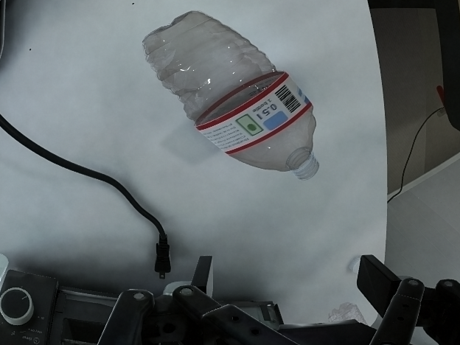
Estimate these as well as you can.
In terms of distance to the camera, between the crushed water bottle at column 271, row 136 and the black power cord at column 163, row 246 the larger belongs to the black power cord.
The breadth of the crushed water bottle at column 271, row 136 is about 7.3 cm.
